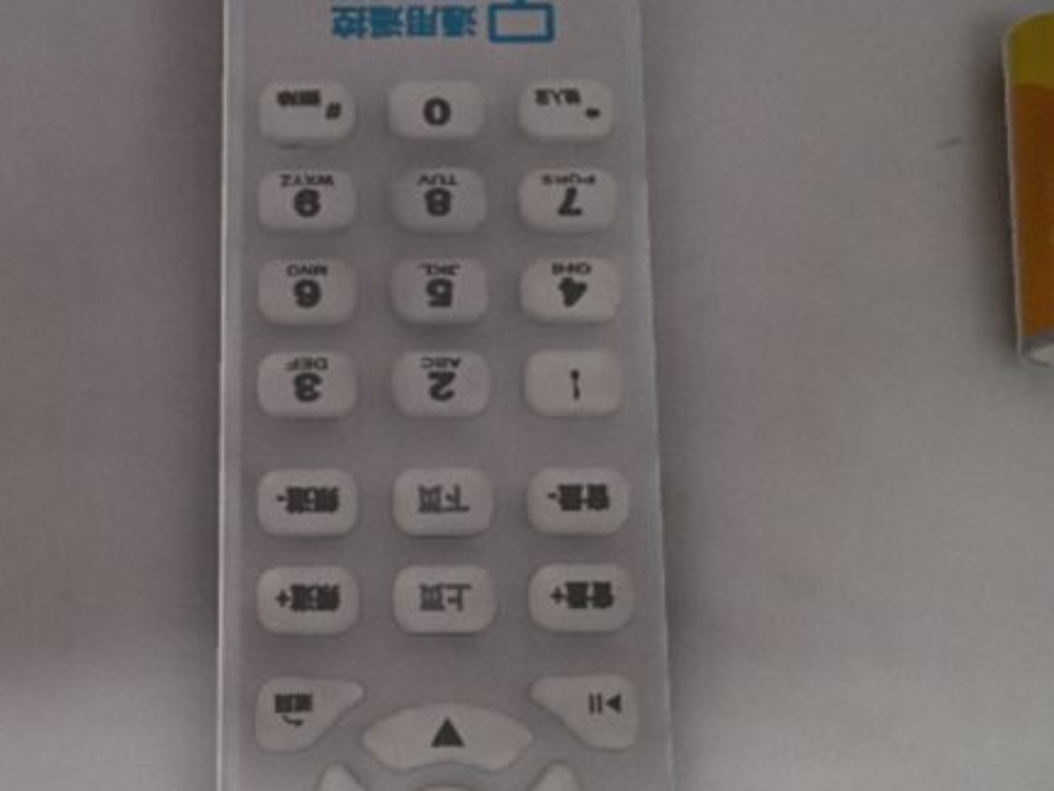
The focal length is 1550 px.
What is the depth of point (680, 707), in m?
0.181
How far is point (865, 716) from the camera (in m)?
0.181
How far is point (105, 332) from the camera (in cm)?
19.1
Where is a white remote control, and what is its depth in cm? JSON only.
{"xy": [371, 760], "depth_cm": 16.1}
